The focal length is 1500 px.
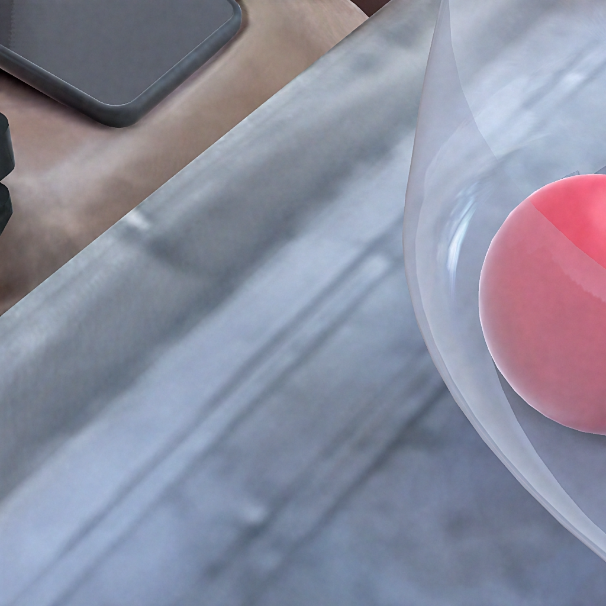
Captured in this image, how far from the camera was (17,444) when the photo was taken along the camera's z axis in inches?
13.00

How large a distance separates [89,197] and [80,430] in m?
0.153

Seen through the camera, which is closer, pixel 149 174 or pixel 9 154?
pixel 9 154

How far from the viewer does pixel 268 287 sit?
369mm

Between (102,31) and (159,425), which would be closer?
(159,425)

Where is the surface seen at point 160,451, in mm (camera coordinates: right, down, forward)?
(-32, 33, 336)

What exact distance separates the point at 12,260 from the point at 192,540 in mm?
176

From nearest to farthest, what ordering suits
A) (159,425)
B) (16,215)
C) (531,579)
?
(531,579) → (159,425) → (16,215)

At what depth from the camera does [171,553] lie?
1.041 feet

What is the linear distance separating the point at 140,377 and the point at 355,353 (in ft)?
0.167

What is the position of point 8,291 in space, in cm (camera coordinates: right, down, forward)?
(-9.2, -0.4, 47.2)

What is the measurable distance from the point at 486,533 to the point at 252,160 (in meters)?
0.113

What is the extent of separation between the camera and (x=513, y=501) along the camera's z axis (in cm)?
32.5

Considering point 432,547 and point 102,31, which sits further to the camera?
point 102,31

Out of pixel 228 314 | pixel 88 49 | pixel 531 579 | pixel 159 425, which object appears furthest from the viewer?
pixel 88 49

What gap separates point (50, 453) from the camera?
33.4cm

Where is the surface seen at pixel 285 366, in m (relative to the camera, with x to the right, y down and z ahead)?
(-0.004, 0.015, 0.352)

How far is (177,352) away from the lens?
355 millimetres

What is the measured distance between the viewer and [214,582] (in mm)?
312

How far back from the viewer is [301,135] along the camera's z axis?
1.262 ft

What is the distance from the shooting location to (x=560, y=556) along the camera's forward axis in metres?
0.316

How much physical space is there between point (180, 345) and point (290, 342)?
0.086 feet

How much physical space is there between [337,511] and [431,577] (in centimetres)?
2.6
